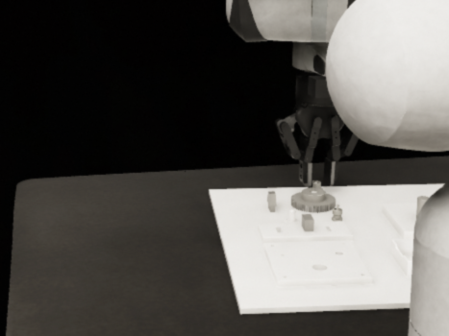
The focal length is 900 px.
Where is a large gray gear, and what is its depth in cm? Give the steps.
Location: (321, 197)
Opposite edges: (291, 200), (335, 200)
Size in pixels = 335 - 291 = 44 px
Real size ~ 6.2 cm
Distance from the camera = focal length * real size / size in pixels = 900 * 6.2 / 44 = 126.8 cm
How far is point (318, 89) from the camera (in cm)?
119.3
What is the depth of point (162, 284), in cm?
103.7
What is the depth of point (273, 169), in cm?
145.5
